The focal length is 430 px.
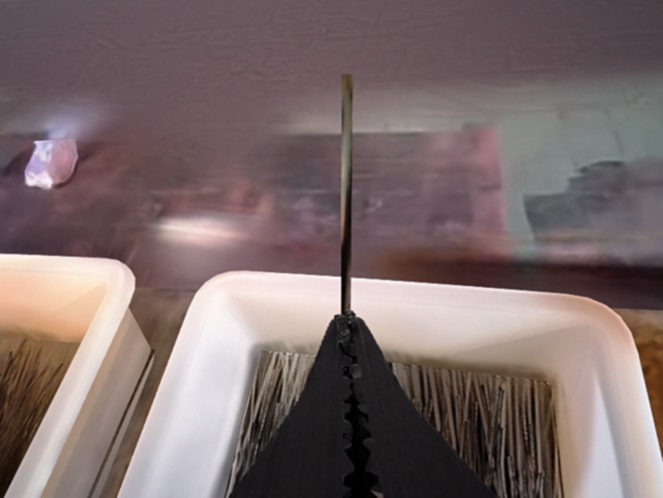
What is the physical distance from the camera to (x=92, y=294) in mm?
406

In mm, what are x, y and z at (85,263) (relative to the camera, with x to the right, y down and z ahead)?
(-221, 13, 388)

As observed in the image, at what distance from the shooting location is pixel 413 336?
350mm

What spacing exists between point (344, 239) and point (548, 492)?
0.308m

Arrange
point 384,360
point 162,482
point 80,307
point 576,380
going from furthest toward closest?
point 80,307
point 576,380
point 162,482
point 384,360

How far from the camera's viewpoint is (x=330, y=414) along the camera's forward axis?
6.7 centimetres

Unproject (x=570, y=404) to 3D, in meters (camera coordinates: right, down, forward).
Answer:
(0.176, 0.114, 0.320)

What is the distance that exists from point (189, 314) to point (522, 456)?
0.900 feet

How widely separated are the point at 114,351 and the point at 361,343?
365 millimetres

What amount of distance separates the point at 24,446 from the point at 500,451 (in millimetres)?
428

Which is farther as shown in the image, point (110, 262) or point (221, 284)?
point (110, 262)

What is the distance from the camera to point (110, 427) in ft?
1.302

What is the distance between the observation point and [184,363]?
0.316 meters

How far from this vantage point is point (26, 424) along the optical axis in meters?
0.422

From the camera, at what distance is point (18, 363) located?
0.473 m

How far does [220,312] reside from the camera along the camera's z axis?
35.5cm

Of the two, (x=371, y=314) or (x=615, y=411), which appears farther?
(x=371, y=314)

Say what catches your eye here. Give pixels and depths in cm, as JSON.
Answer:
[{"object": "thin dark stick", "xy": [346, 277], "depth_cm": 10.7}, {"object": "white tray", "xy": [32, 297], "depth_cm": 42.8}]
